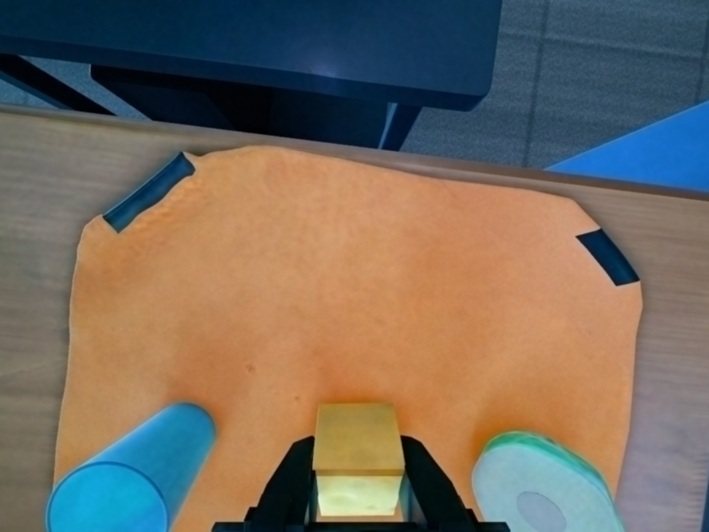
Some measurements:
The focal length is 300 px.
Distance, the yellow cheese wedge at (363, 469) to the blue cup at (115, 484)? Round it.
0.11m
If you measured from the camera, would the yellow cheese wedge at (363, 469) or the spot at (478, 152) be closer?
the yellow cheese wedge at (363, 469)
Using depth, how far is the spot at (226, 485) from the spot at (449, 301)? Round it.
0.15m
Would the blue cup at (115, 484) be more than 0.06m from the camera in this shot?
yes
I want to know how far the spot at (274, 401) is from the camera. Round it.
0.16m
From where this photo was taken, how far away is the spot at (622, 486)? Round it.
0.17m
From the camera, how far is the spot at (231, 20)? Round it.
0.18m
